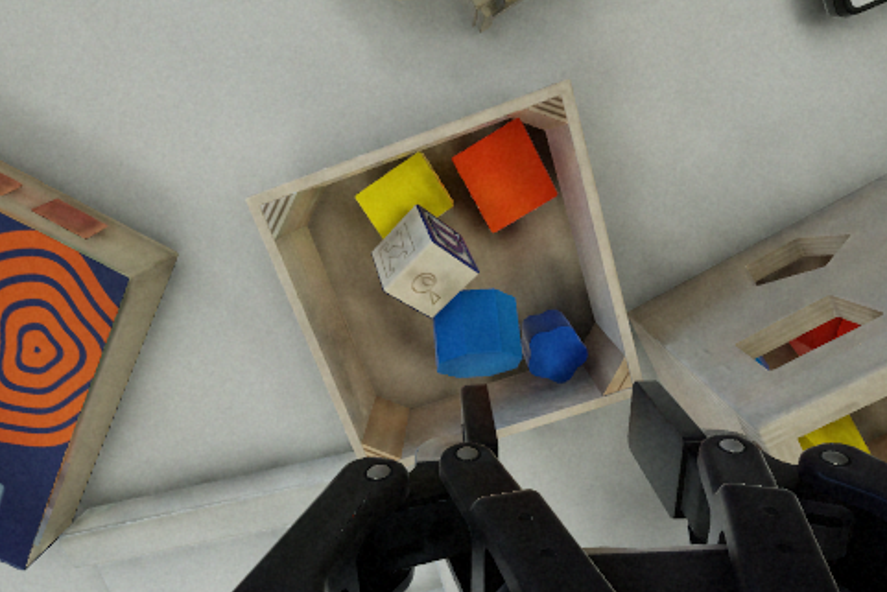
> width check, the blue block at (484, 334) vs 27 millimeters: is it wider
Yep
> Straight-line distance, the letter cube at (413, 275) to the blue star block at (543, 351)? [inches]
About 2.9 inches
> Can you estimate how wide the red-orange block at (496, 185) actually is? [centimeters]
About 3.5 centimeters
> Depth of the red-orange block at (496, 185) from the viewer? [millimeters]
About 268 millimeters
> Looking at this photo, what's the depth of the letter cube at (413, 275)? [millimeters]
About 244 millimeters
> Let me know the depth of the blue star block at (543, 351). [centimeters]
About 27.9 centimeters
